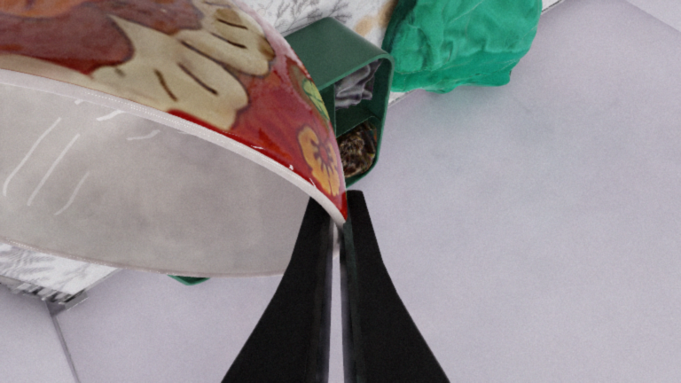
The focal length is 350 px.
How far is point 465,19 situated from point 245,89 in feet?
1.522

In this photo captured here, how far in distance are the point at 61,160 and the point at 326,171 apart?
0.110 meters

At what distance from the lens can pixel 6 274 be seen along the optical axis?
0.363m

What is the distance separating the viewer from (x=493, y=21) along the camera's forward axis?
474 millimetres

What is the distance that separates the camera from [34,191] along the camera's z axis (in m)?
0.121

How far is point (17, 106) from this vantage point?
0.111 metres

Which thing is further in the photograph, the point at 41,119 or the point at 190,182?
the point at 190,182

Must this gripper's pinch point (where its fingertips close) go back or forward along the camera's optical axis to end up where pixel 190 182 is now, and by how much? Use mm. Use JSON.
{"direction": "forward", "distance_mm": 47}

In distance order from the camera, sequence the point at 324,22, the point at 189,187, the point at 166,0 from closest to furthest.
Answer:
1. the point at 166,0
2. the point at 189,187
3. the point at 324,22

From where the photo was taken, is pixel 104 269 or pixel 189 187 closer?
pixel 189 187

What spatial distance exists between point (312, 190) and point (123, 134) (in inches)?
4.31

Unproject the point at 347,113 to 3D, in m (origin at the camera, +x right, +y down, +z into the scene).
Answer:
(0.008, -0.097, 0.442)

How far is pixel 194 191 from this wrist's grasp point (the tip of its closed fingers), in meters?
0.079

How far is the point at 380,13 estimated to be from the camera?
1.367 ft

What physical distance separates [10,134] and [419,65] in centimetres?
44.3

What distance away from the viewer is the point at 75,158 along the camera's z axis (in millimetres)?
131

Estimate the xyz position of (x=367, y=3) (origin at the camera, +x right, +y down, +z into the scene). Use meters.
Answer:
(0.030, -0.209, 0.391)

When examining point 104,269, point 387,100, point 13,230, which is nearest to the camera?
point 13,230

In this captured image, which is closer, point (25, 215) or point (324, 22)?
point (25, 215)

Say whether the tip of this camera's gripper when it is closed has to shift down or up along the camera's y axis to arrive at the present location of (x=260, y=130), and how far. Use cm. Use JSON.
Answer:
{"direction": "up", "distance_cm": 1.9}

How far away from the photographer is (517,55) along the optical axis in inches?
20.74

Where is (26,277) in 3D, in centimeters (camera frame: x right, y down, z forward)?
(-34.1, 9.3, 38.2)

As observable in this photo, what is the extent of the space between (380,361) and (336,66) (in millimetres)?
297

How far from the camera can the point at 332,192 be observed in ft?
0.250

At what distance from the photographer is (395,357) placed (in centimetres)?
6.3

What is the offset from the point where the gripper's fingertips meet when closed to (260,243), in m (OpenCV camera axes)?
(-0.033, 0.013, 0.040)

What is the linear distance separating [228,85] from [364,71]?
299mm
